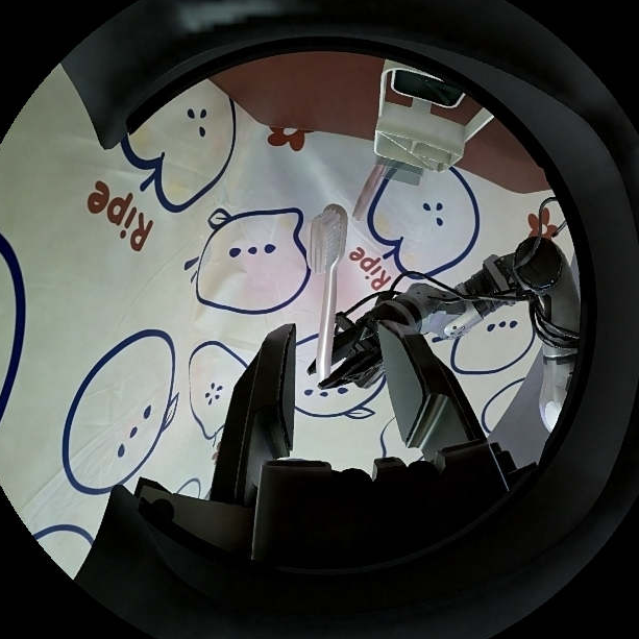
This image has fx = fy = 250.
In this image, the depth of the white toothbrush holder near (424, 131) is roughly sixteen centimetres.
The direct distance between the spot at (536, 142) and the white toothbrush holder near (424, 131) works out to twenty-three centimetres.
For the spot at (542, 390) versus the spot at (264, 455), the deeper object is the spot at (542, 390).
The spot at (542, 390) and the spot at (264, 455) are thirty-five centimetres apart.
The offset in depth of the spot at (260, 364) relative to the spot at (486, 542) is six centimetres.
Along the camera's viewing axis, the spot at (280, 76) is twenty-two centimetres out.
Measured point to point, the spot at (260, 364) and the spot at (486, 542) are seven centimetres apart.
Looking at the spot at (536, 142) and the spot at (480, 139), the camera sits closer to the spot at (536, 142).
